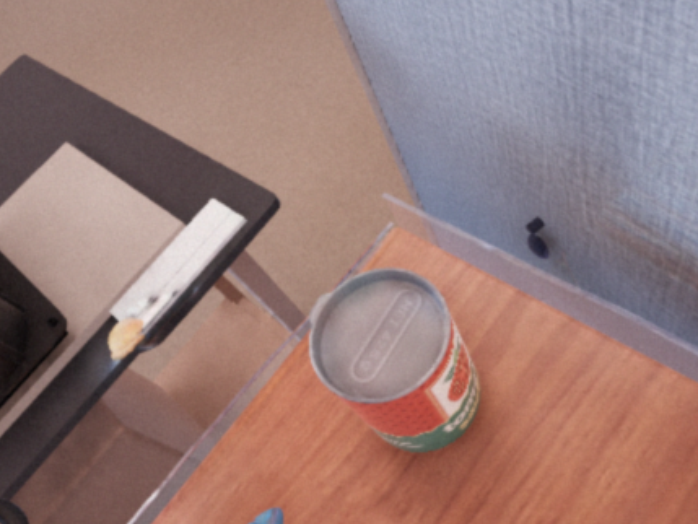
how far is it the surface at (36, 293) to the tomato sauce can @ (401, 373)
approximately 0.316 m
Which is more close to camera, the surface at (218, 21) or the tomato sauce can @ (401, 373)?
the tomato sauce can @ (401, 373)
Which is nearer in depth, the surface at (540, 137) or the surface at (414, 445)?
the surface at (414, 445)
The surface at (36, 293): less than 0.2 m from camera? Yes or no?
no
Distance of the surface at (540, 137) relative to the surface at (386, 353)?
approximately 0.227 m
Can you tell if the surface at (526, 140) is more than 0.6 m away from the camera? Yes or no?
no
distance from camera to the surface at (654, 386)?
approximately 0.297 m
